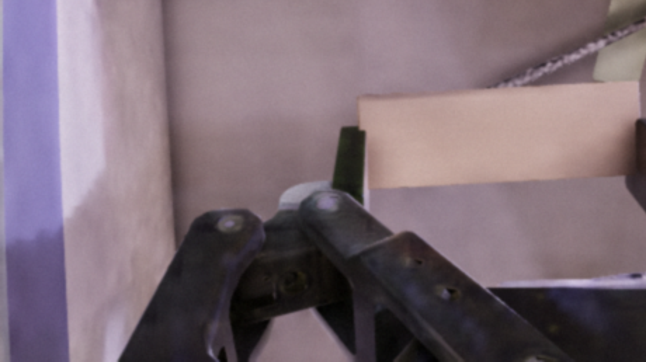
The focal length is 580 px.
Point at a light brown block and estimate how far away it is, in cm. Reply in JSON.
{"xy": [459, 141], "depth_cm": 15.5}
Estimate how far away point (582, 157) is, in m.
0.156
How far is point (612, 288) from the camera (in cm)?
9.5
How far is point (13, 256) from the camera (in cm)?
12.6
